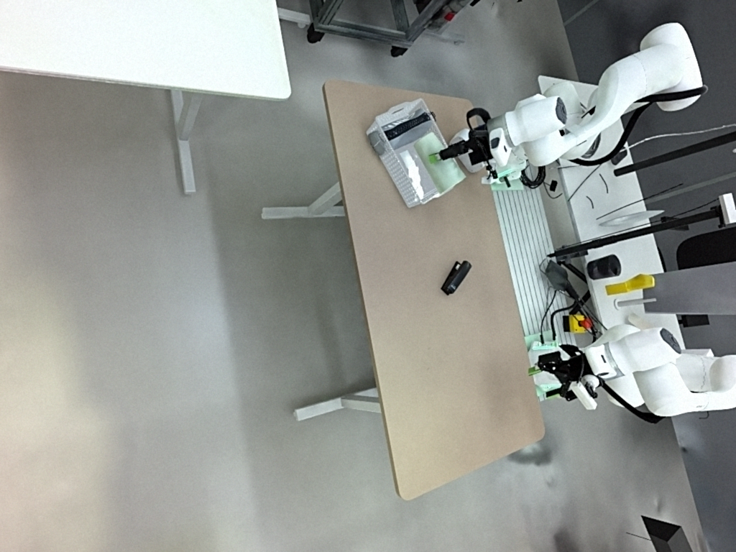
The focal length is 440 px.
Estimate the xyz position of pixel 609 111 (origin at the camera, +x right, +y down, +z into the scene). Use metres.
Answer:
(0.621, -0.422, 1.121)

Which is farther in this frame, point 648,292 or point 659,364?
point 648,292

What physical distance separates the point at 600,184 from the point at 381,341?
1.437 m

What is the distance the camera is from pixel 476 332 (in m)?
1.391

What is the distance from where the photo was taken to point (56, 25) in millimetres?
942

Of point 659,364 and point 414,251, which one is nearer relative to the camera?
point 659,364

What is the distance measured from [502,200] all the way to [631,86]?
2.375 ft

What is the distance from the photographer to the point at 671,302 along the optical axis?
169.9 cm

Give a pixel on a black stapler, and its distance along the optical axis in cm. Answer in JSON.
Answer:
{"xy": [456, 272], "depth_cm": 135.3}

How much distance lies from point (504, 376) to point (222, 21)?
1314mm

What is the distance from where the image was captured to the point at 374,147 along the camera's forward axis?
4.298 feet

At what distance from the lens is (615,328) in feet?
4.572

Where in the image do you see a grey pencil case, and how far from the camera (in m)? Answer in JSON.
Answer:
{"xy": [417, 126], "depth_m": 1.302}

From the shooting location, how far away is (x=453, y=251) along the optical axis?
1.404m

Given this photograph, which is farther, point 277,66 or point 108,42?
point 277,66

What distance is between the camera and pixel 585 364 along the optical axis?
110.5cm

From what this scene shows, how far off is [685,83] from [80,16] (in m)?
1.472

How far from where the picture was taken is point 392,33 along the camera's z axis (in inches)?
96.56

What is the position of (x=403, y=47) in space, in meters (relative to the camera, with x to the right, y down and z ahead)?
(0.208, -1.336, 2.548)
